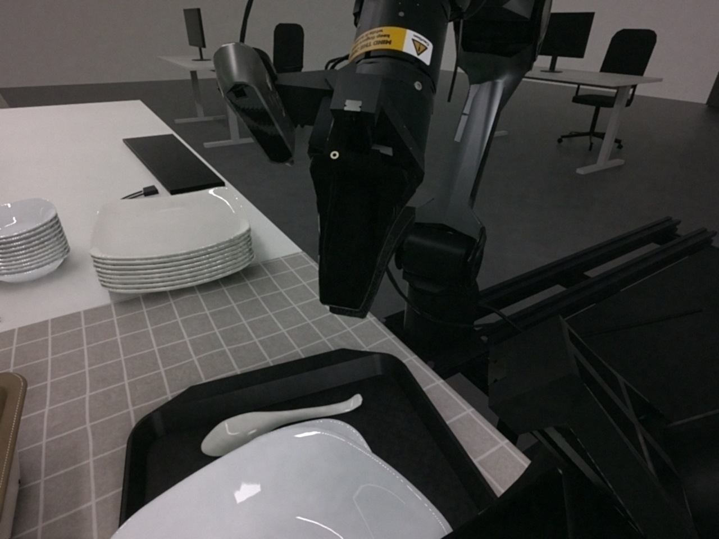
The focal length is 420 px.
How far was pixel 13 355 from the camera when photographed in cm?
52.2

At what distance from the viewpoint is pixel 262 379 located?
46.1 cm

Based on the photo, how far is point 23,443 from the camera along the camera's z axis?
1.358 ft

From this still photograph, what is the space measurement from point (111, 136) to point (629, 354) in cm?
169.4

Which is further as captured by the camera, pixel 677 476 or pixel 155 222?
pixel 155 222

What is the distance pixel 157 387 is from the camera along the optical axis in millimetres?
481

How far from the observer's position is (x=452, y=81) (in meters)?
0.35

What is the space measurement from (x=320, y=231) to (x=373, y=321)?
39.1 centimetres

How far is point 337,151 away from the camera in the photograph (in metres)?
0.23

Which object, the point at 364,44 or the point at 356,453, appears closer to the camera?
the point at 356,453

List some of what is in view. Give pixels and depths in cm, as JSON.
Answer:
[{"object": "plate", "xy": [215, 221], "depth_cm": 72.6}, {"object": "black slab", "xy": [159, 161], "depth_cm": 120.3}, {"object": "white spoon", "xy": [230, 428], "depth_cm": 40.5}]

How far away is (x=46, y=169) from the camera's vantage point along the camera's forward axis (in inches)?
46.13

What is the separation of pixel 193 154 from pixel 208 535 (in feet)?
4.15

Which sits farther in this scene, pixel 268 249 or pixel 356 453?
pixel 268 249

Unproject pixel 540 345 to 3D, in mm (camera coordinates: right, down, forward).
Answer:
(39, 17, 91)

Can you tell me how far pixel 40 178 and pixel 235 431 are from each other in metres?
1.08

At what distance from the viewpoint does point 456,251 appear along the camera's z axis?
47.9 centimetres

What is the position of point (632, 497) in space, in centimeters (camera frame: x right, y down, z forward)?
(5.3, 4.4, 8.1)
